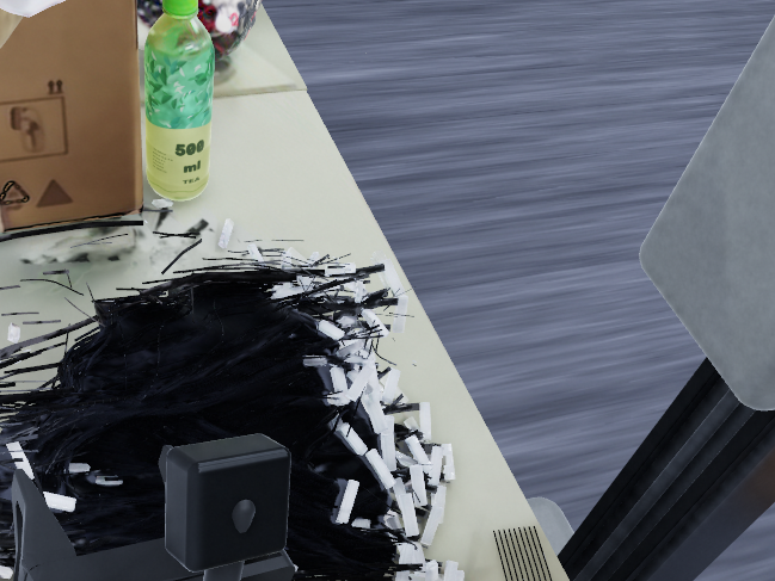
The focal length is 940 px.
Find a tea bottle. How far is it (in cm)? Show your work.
Pixel: (182, 119)
Edge pixels: (144, 103), (212, 103)
Size in pixels = 212 − 144 = 68 px
True size ≈ 6.2 cm
Depth = focal length × true size ÷ size in pixels = 940 × 6.2 ÷ 68 = 85.7 cm
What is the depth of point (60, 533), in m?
0.380
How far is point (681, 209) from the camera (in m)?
0.675
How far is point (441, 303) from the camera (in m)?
1.954
